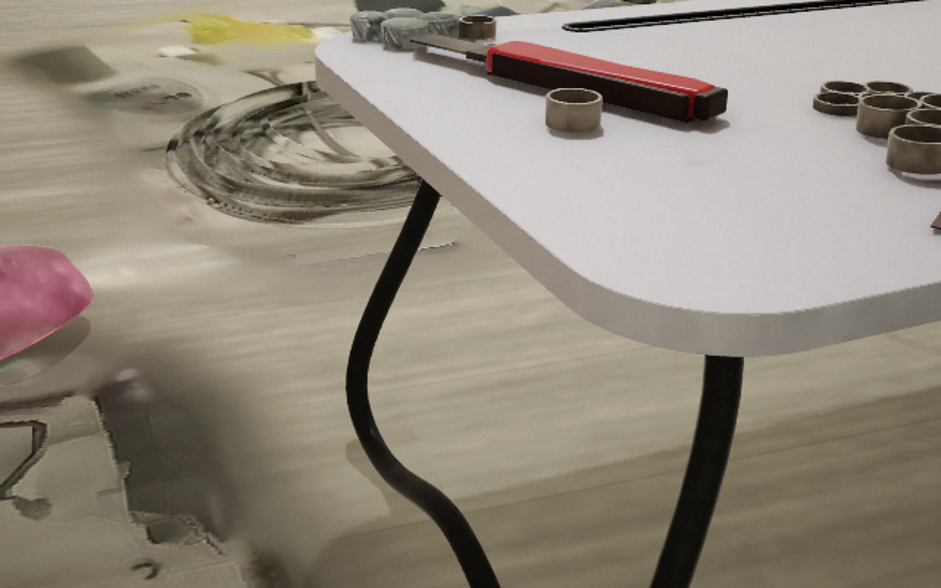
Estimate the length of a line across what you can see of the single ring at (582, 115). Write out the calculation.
Physical size ≈ 2.5 cm
Edges: (545, 110), (601, 110)
Size in the image = 601 - 545 = 56 px
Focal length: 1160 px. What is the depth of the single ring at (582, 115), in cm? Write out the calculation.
Depth = focal length × physical size / size in the image = 1160 × 2.5 / 56 = 51.8 cm
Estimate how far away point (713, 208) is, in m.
0.446
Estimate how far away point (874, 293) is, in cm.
38.1
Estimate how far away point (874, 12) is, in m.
0.749
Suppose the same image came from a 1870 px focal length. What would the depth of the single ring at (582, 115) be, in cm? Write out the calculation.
Depth = focal length × physical size / size in the image = 1870 × 2.5 / 56 = 83.5 cm
